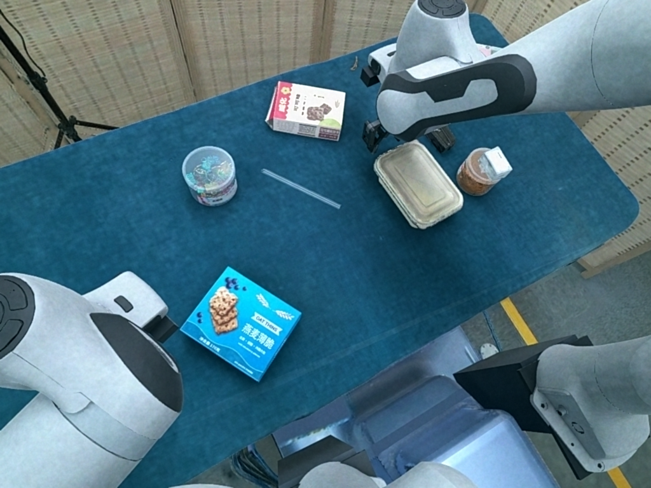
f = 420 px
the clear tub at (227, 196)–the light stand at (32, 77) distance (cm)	69.4
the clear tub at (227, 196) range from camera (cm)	83.2
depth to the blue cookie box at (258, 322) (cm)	72.6
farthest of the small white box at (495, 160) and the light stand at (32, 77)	light stand
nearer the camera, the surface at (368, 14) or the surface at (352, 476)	surface at (352, 476)
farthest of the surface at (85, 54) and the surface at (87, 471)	surface at (85, 54)
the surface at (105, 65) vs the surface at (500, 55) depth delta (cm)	90.4
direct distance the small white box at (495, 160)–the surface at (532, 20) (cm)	71.1
